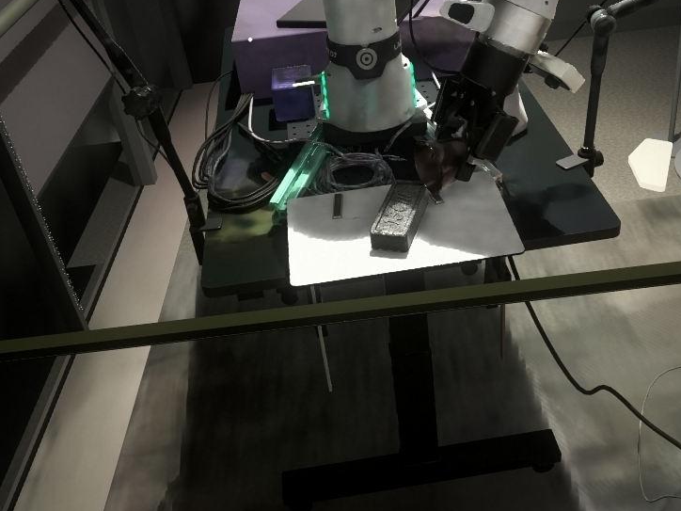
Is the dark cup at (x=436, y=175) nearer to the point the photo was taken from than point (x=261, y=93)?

Yep

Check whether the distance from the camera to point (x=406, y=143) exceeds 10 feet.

Nope

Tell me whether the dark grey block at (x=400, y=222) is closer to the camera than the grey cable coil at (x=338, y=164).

Yep

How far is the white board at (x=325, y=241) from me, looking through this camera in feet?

3.4

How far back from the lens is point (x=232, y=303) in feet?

7.6

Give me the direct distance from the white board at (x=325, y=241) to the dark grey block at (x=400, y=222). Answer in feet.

0.3

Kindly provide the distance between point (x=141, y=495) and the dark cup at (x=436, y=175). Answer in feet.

3.7

